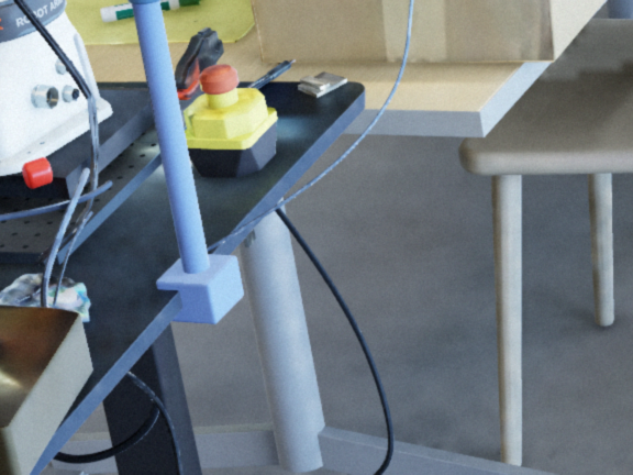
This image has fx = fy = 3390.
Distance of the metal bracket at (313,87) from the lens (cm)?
346
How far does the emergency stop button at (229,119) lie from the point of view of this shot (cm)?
327
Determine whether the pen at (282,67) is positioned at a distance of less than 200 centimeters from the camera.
no
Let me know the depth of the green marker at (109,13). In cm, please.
391
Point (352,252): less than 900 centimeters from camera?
yes
